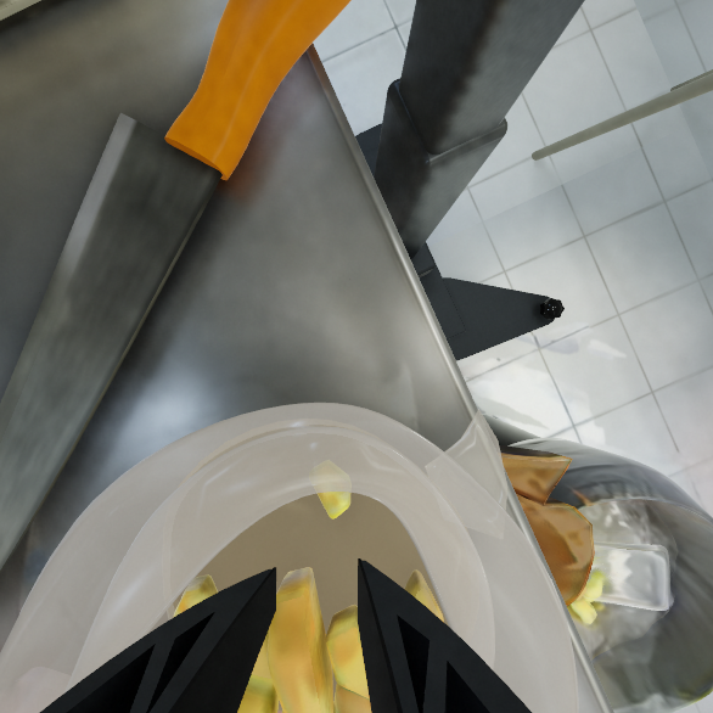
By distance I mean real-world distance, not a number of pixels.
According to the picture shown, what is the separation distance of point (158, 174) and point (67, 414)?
10.4cm

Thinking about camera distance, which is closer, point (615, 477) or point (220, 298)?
point (220, 298)

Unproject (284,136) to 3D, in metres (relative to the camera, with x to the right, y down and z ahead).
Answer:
(-0.032, -0.096, 0.120)

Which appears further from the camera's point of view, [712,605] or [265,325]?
[712,605]

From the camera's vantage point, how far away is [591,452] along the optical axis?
55.0 centimetres

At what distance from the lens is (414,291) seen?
12.5 centimetres

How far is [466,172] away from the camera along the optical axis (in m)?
0.404

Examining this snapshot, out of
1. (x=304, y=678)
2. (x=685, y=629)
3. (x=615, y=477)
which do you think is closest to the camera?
(x=304, y=678)

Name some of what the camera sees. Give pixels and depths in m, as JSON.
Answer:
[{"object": "yellow food chunk", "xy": [308, 660], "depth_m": 0.103}, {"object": "long knife", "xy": [73, 364], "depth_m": 0.109}]

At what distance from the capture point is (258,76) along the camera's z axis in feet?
0.339

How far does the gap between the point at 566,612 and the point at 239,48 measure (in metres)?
0.270

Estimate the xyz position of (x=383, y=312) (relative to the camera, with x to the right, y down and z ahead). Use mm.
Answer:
(11, -20, 125)

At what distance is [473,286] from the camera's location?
0.929 meters

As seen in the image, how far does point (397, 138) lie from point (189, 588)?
479 millimetres

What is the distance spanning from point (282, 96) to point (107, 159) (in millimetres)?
77

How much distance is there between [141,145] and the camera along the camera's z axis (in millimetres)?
107

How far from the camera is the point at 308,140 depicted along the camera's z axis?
120 mm

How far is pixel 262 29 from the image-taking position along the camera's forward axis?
0.100 meters
